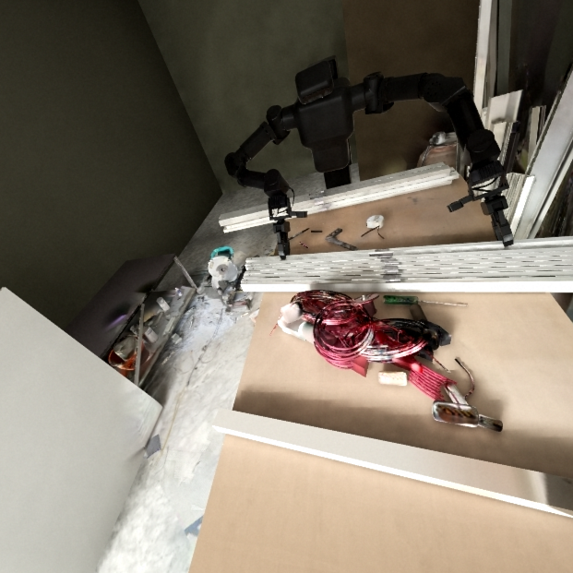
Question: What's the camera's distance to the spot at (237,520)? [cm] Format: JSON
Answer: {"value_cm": 64.7}

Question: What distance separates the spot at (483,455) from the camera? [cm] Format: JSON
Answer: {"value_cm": 63.3}

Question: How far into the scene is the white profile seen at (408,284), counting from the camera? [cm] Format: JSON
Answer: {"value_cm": 100.7}

